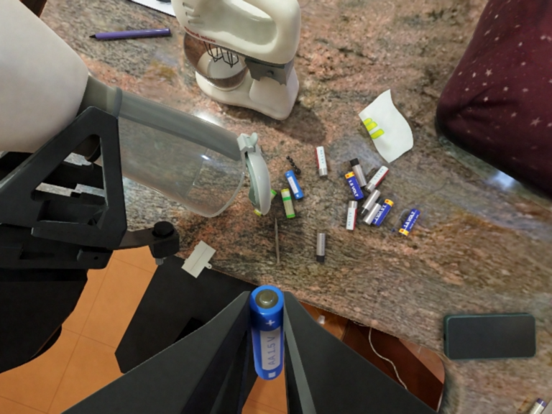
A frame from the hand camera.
[INFO] object length the white wavy sheet @ x=395, y=132: 10.4 cm
[INFO] the black phone @ x=507, y=331 maximum length: 16.6 cm
[INFO] the black phone @ x=507, y=331 width: 7.9 cm
[INFO] the blue battery @ x=262, y=318 depth: 8.5 cm
[INFO] width of the white wavy sheet @ x=395, y=132: 6.2 cm
